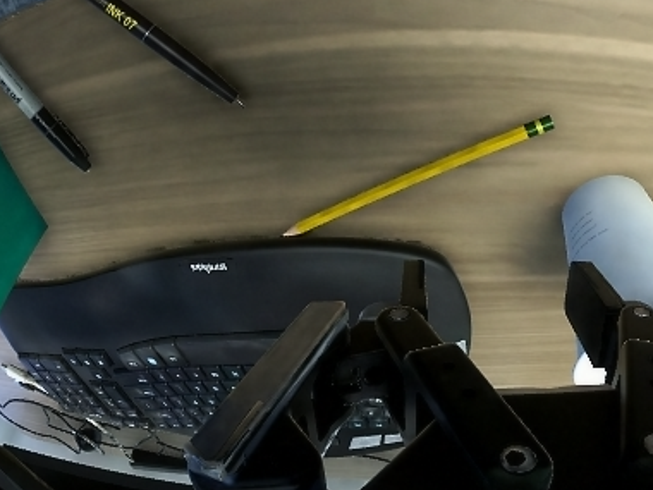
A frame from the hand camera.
Input: For this image, determine the depth of the yellow pencil seen at (411, 179). Report lengths in cm. Use a full sentence.
Output: Relative to the camera, the yellow pencil seen at (411, 179) sits at a depth of 25.3 centimetres.
Input: Which sits further from the lens, the black pen seen at (136, 21) or the spot at (322, 351)? Use a full sentence.
Output: Of the spot at (322, 351) and the black pen seen at (136, 21), the one sitting further away is the black pen seen at (136, 21).
Input: If you measured straight from the spot at (456, 36) to the black pen seen at (136, 21) with a ruler, what would you get (cm)? Use a full sentence.
Output: A straight line from the spot at (456, 36) to the black pen seen at (136, 21) would be 15.2 centimetres long.
